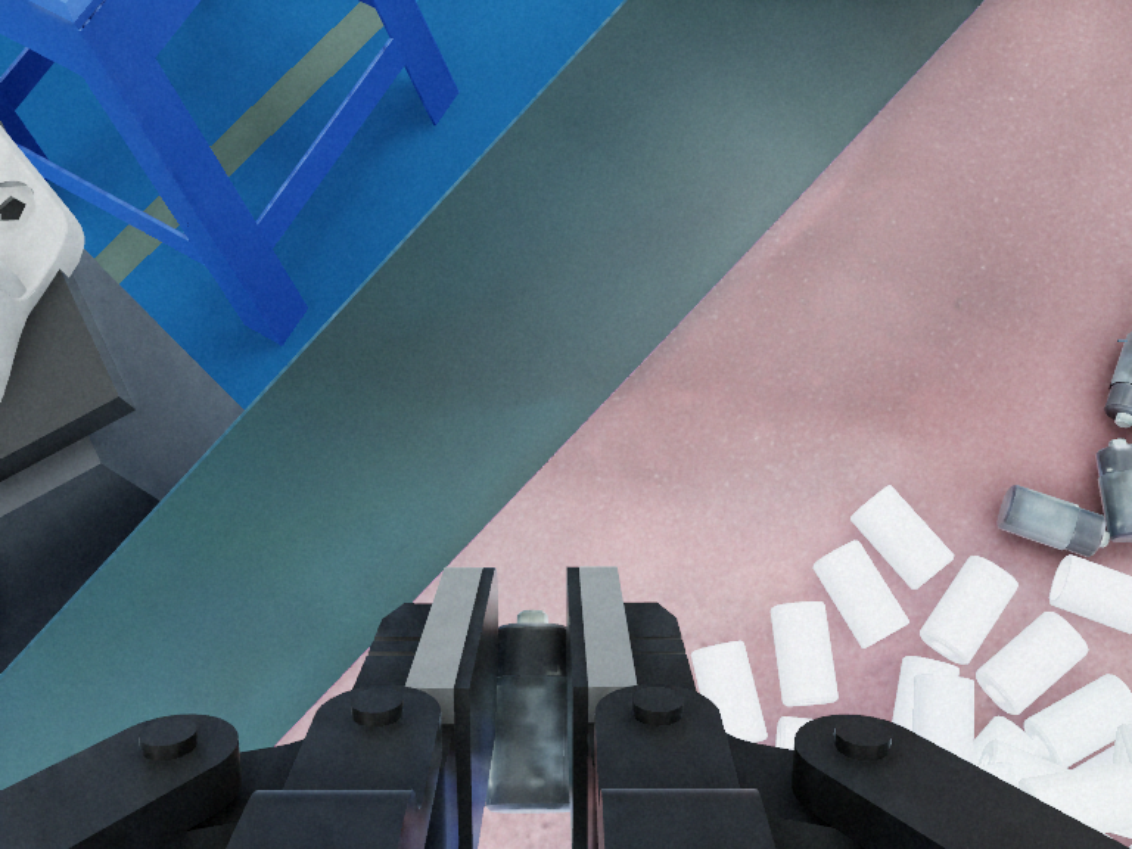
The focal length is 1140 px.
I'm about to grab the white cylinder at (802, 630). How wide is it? 1.3cm
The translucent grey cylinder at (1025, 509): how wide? 1.2cm
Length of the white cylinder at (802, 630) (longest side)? 2.5cm
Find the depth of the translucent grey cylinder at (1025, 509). 29.2cm
